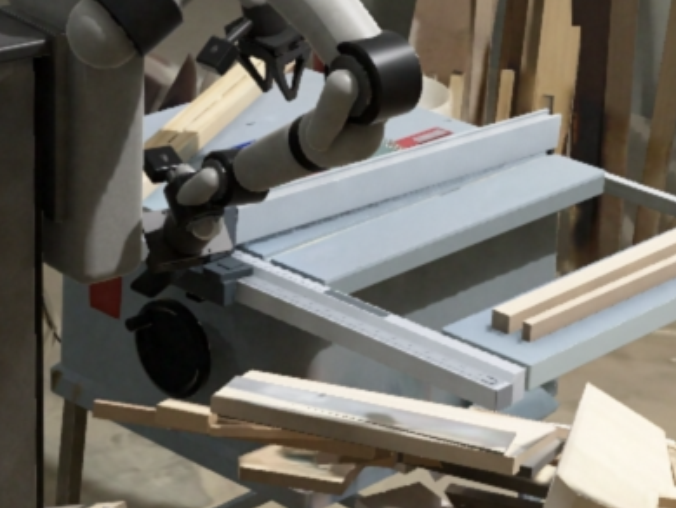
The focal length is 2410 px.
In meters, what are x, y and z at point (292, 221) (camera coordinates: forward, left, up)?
(3.002, 0.056, 0.040)

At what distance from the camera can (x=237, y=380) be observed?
85.34 inches

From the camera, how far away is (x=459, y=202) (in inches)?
123.22

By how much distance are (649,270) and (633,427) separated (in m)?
0.799

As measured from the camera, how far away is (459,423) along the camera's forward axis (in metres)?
2.079

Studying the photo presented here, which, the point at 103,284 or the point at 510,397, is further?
the point at 103,284

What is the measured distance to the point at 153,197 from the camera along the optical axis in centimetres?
309.9

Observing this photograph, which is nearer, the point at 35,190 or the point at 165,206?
the point at 35,190

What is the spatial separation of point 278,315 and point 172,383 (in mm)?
286

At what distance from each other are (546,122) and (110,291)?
2.097 ft

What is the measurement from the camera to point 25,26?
2.634m

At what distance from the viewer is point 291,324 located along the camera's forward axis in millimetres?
2856

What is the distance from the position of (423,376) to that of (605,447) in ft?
2.222

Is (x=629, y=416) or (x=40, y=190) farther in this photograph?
(x=40, y=190)

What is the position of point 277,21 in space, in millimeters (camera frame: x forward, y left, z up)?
(3064, 77, 295)

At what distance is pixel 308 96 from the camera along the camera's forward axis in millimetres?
3490

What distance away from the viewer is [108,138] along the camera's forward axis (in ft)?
8.723
